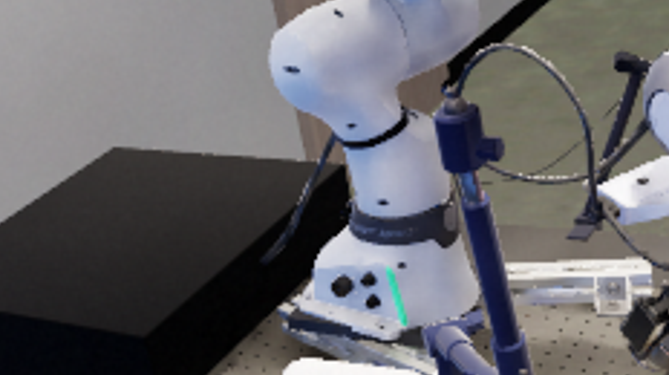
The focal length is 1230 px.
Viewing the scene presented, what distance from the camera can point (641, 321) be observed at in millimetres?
1089

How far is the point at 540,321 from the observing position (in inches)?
59.00

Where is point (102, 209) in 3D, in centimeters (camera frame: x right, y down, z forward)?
(-33.5, 3.1, 177.4)

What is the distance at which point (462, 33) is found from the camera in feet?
4.464

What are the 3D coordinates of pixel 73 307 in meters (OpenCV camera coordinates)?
(-0.323, 0.148, 1.515)

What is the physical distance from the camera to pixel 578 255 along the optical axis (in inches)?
64.82

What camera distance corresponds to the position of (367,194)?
1391 millimetres

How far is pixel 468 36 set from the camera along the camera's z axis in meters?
1.374

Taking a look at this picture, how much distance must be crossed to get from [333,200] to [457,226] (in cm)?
35.3

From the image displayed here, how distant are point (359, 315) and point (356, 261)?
0.072m

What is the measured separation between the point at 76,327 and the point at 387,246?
0.390 m

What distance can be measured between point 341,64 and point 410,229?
0.725 feet

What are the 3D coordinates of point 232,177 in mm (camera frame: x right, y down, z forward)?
(-149, -14, 1795)

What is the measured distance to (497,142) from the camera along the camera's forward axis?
767 millimetres

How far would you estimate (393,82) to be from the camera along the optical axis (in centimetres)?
132.1

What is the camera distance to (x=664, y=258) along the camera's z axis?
1.600 metres

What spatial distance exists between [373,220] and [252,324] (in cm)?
28.8

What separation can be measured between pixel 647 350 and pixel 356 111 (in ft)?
1.283
